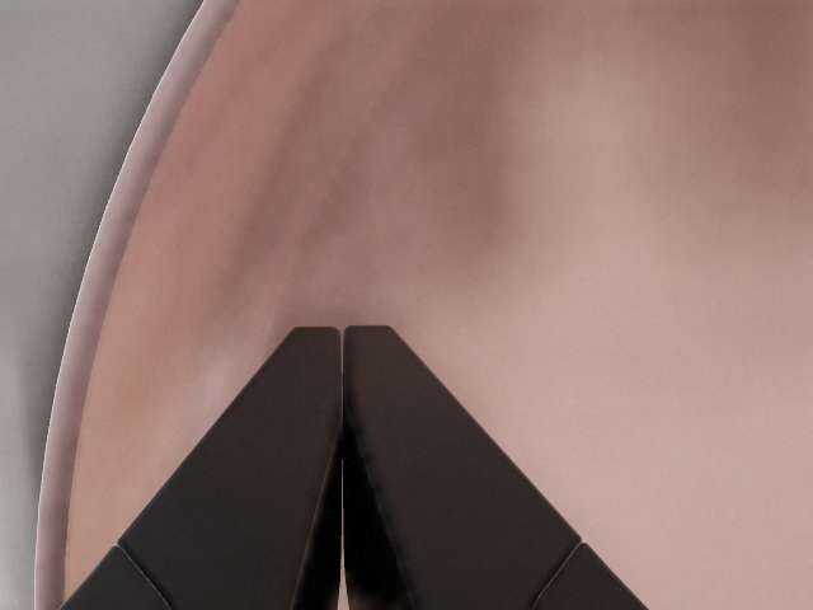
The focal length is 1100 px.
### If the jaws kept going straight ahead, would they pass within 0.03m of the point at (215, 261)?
Yes

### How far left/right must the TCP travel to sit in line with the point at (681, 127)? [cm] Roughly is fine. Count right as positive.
4

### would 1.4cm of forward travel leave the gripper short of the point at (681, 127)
Yes

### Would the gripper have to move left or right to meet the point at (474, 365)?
right

